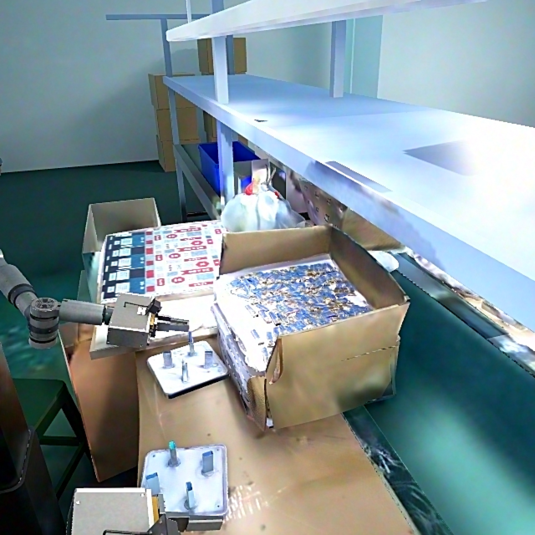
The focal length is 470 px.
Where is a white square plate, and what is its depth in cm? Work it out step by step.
Location: (196, 373)
Edge pixels: (156, 382), (217, 354)
Size in the image = sqrt((217 - 156)^2 + (382 - 354)^2) = 67 px
Physical size: about 15.4 cm
Distance = focal length * physical size / size in the image = 470 * 15.4 / 67 = 108.0 cm
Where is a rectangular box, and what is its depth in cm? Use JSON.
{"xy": [92, 353], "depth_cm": 111.2}
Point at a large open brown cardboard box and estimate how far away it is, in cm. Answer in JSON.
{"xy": [303, 389], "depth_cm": 87.0}
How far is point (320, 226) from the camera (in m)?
1.189
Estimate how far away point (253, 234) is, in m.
1.147
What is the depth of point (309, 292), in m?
1.082
